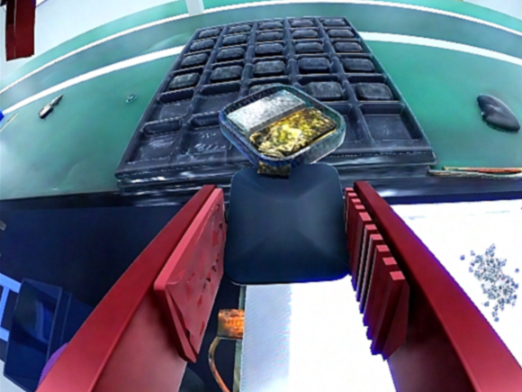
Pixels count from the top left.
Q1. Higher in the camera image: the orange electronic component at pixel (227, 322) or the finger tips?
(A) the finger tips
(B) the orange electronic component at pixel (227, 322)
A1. A

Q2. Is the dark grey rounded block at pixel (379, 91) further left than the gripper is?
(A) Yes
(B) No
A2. B

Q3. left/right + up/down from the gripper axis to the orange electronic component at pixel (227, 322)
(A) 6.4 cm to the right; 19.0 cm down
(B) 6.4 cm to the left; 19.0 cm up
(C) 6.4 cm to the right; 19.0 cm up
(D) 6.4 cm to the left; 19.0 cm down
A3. D

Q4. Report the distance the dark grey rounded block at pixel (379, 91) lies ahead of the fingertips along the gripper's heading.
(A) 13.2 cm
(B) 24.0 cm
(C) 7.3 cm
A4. B

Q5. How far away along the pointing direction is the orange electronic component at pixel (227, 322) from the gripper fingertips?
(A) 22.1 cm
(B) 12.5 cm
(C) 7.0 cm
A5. B

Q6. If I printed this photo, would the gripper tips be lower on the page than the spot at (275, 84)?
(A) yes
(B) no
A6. A

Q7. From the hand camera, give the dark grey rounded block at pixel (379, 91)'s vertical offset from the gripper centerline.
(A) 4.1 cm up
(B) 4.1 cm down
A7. A

